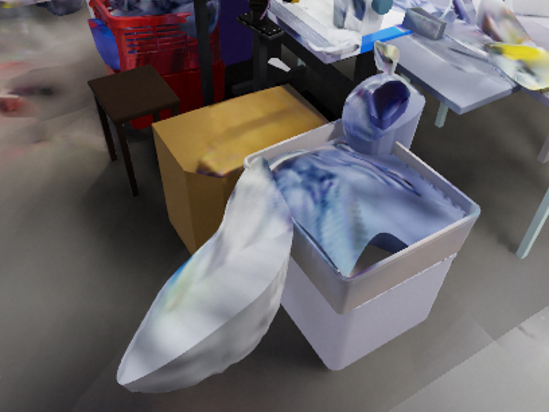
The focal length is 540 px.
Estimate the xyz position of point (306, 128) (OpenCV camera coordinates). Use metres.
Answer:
(0.122, -0.297, 2.086)

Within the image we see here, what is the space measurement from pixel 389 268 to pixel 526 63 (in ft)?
3.22

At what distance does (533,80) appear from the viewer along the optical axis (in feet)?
6.17

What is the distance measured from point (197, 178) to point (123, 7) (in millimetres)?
1278

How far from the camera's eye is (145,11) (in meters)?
2.67

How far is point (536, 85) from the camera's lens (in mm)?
1864

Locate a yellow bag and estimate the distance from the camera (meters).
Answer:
(546,72), 1.886 meters

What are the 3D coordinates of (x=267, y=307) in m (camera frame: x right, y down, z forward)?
(-0.020, 0.280, 1.503)

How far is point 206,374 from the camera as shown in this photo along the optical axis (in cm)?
153.5

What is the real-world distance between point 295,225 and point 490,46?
3.648ft

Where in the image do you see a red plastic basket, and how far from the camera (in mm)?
[159,53], 2712 mm

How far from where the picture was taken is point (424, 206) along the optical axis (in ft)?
5.62

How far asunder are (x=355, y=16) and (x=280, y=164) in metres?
0.67

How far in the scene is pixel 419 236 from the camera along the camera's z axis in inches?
63.85

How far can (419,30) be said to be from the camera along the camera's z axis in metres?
2.16

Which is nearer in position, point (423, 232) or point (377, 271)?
point (377, 271)

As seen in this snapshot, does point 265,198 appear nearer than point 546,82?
Yes

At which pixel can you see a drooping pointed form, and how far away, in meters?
(185,315), 1.466 meters

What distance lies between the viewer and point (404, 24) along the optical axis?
2.19 metres

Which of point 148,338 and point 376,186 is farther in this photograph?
point 376,186
